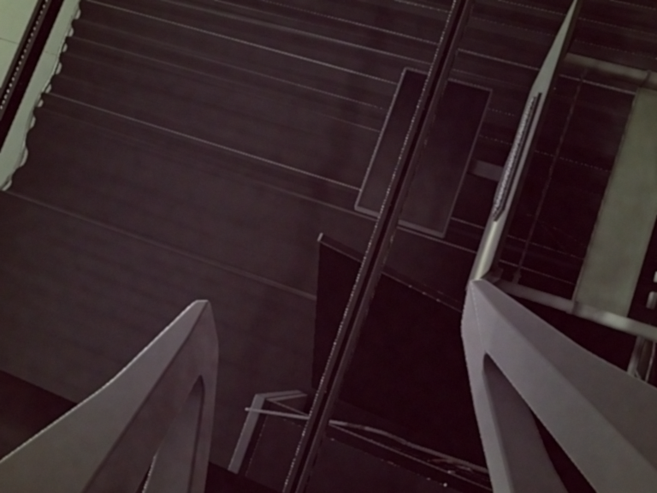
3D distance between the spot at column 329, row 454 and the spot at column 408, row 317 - 0.4 m.
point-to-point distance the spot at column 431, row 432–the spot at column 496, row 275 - 0.7 m.
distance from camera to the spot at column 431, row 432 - 1.9 m.
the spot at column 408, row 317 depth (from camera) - 1.5 m.
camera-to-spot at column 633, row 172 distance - 1.7 m.
